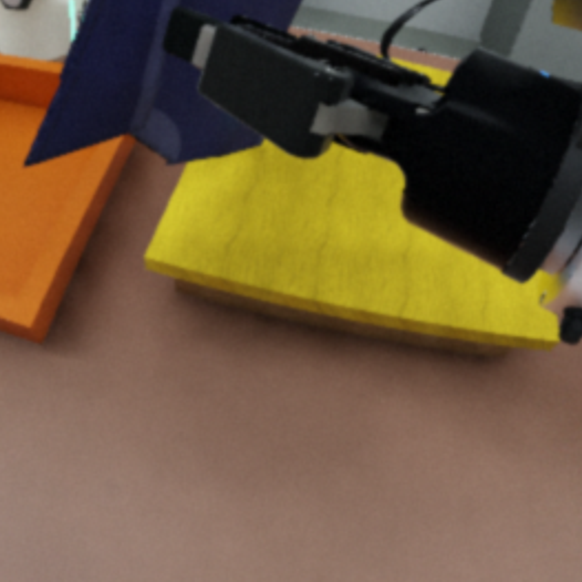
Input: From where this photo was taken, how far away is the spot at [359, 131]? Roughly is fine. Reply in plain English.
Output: The photo places the spot at [359, 131] at a depth of 0.16 meters.
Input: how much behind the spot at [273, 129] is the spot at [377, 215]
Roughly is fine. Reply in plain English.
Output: With the spot at [273, 129] set to zero depth, the spot at [377, 215] sits at 0.35 meters.
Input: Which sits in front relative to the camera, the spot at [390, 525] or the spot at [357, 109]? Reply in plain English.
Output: Depth-wise, of the spot at [390, 525] and the spot at [357, 109], the nearer is the spot at [357, 109].
